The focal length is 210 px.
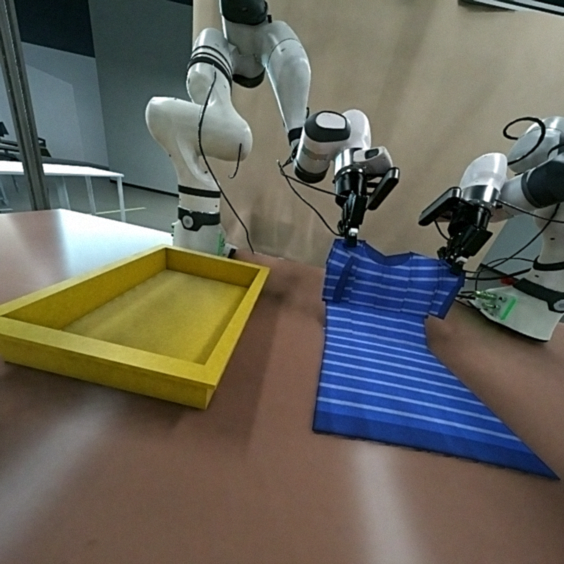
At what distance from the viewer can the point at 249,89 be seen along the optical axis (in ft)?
3.91

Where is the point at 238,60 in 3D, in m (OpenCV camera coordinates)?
(-0.126, -0.637, 0.616)

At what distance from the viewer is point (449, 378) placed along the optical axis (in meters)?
0.41

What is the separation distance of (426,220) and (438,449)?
0.52m

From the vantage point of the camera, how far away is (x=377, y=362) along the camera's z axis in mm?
412

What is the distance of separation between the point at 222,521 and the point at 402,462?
0.21 m

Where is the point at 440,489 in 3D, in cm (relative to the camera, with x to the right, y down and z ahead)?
(18.1, 23.8, 24.5)

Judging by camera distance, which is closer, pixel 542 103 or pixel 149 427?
pixel 149 427

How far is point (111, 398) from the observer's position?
263mm

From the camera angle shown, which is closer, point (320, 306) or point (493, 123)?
point (320, 306)

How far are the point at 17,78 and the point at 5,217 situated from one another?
45.6cm

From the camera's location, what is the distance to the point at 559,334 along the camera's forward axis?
0.74 metres

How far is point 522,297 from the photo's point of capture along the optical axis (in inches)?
24.78

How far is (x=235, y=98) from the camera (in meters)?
1.24

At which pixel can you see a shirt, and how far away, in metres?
[413, 403], 0.341 metres

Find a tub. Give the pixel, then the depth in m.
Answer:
(114, 329), 0.357 m

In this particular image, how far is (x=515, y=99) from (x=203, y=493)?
1939 mm

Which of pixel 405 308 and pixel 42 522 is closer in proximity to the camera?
pixel 42 522

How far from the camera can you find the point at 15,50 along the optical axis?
0.69m
